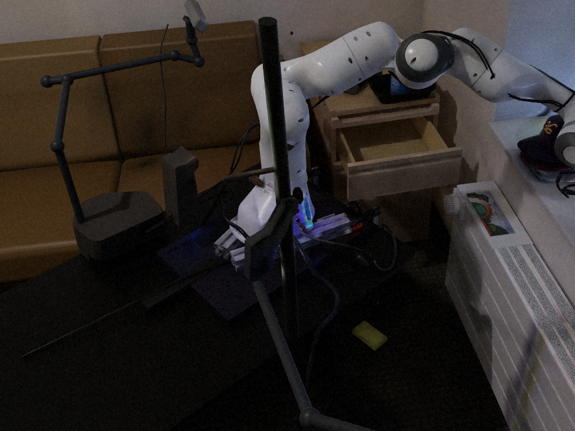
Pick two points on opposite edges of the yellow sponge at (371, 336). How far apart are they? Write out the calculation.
Physical size ≈ 11.6 cm
Edge pixels: (357, 326), (382, 345)
Size in pixels = √((382 - 357)² + (345 - 326)²) = 31 px
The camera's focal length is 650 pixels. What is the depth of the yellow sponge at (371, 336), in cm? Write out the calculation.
Depth = focal length × physical size / size in pixels = 650 × 11.6 / 31 = 243.2 cm
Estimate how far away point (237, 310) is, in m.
1.49
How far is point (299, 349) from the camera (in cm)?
224.6
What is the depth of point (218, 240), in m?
1.62
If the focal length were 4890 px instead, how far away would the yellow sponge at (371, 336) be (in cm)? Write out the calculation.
Depth = focal length × physical size / size in pixels = 4890 × 11.6 / 31 = 1829.8 cm
